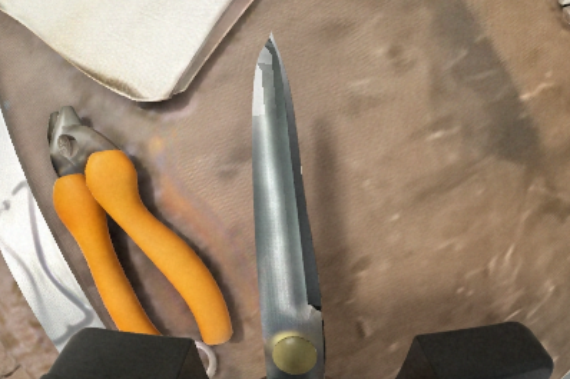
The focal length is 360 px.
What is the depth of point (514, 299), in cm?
19.4
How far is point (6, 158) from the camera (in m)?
0.170
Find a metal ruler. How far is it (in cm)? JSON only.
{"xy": [70, 303], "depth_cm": 17.6}
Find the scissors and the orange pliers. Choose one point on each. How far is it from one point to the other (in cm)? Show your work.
Scissors: pixel (292, 239), depth ≈ 12.6 cm
Orange pliers: pixel (93, 158), depth ≈ 15.6 cm
Gap in the image plane ≈ 10.3 cm
Depth gap = 15.6 - 12.6 = 3.0 cm
Total distance = sqrt(gap in the image plane^2 + depth gap^2) = sqrt(10.3^2 + 3.0^2) = 10.7 cm
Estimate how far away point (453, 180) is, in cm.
18.8
